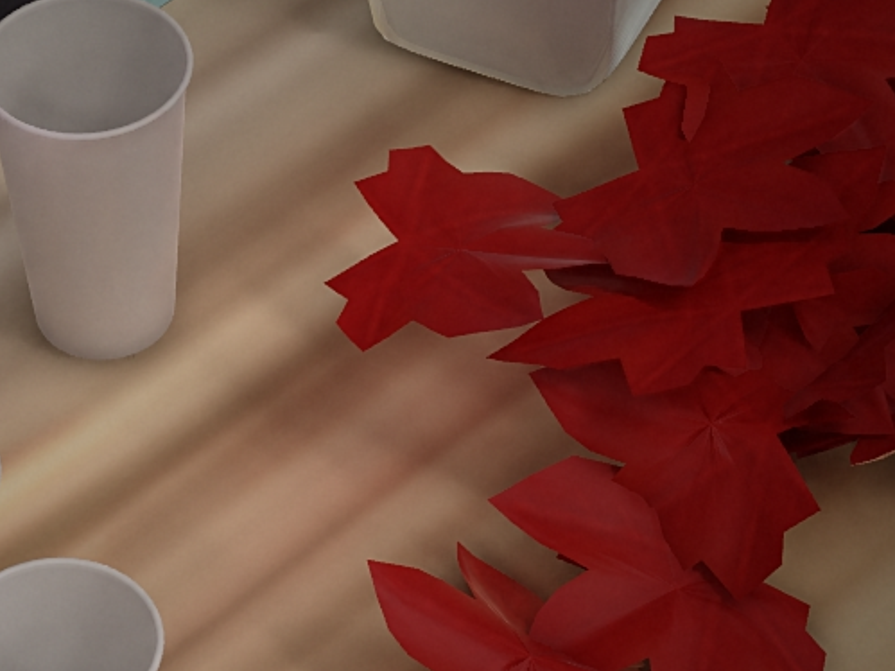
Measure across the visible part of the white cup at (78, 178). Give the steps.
Physical span ≈ 6.4 cm
Edges: (9, 196), (182, 152)
Span in pixels = √((182 − 9)² + (196 − 152)²) = 179 px
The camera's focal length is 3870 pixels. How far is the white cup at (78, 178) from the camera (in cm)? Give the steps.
Distance from the camera = focal length × physical span / span in pixels = 3870 × 6.4 / 179 = 138.4 cm
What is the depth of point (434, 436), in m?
1.40
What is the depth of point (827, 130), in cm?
137.1
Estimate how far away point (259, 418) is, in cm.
140.7
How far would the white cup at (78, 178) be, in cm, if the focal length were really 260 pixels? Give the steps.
Distance from the camera = focal length × physical span / span in pixels = 260 × 6.4 / 179 = 9.3 cm
